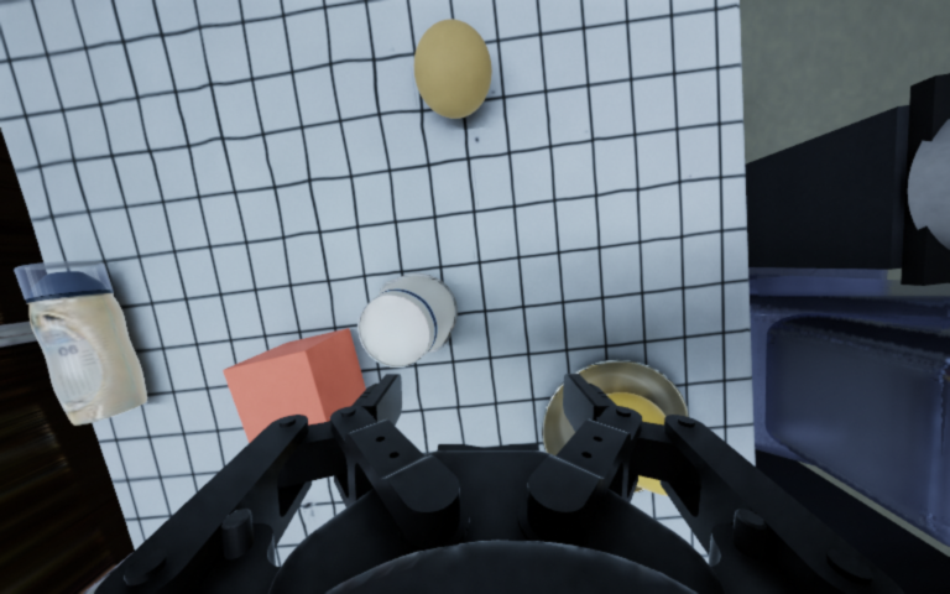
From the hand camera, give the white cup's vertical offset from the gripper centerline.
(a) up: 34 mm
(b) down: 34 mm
(a)
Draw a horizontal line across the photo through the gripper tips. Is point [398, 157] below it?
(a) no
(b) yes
(a)
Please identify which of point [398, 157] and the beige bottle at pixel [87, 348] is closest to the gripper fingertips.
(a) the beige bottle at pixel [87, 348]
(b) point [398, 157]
(b)
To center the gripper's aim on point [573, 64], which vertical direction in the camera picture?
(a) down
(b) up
(b)
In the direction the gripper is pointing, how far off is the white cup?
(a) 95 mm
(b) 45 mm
(b)
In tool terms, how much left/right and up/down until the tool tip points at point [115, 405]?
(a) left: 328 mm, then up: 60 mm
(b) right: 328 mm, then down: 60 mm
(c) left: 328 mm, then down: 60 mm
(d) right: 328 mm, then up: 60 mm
(c)
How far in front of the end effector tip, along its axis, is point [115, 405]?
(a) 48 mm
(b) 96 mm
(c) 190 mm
(b)
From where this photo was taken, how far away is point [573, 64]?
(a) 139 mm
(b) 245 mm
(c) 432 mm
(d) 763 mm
(b)
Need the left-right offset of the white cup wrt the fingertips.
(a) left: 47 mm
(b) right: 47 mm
(a)
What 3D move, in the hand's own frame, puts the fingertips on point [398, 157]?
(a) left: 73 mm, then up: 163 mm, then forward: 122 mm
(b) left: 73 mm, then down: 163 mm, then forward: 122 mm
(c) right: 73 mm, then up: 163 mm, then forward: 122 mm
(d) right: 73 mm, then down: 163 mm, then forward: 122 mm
(a)
